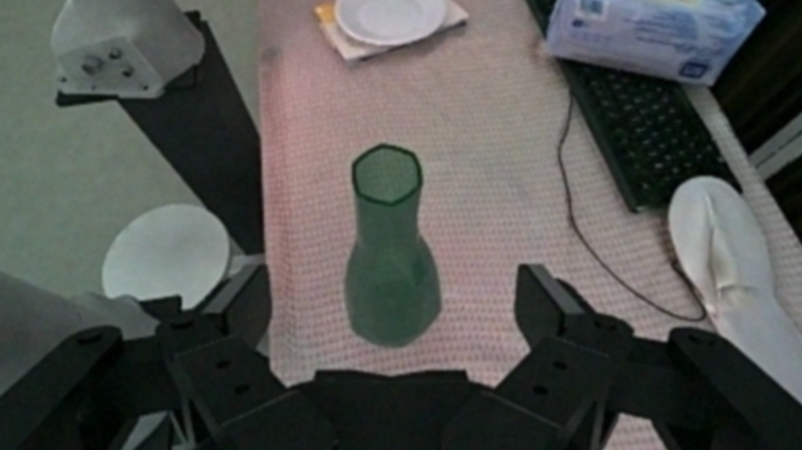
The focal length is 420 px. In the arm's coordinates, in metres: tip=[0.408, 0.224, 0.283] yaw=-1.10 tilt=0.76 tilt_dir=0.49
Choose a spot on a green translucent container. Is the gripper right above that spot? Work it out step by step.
Green translucent container: pixel (381, 252)
Spot straight below the gripper: (397, 385)
Gap right in the picture ~ -0.009 m
Gap up in the picture ~ 0.061 m
Picture right, in the arm's axes = (cos(yaw), sin(yaw)) = (cos(-1.10), sin(-1.10)) = (0.454, -0.891)
Picture up, in the arm's axes = (-sin(yaw), cos(yaw)) = (0.891, 0.454)
Move = gap right * picture right + gap up * picture up = -0.009 * (0.454, -0.891) + 0.061 * (0.891, 0.454) = (0.050, 0.036) m
New position = tip + move = (0.408, 0.224) + (0.050, 0.036) = (0.458, 0.260) m
Length of the move = sqrt(0.050**2 + 0.036**2) = 0.062 m
Lined up (within 0.02 m)? 0.062 >= 0.02, so no
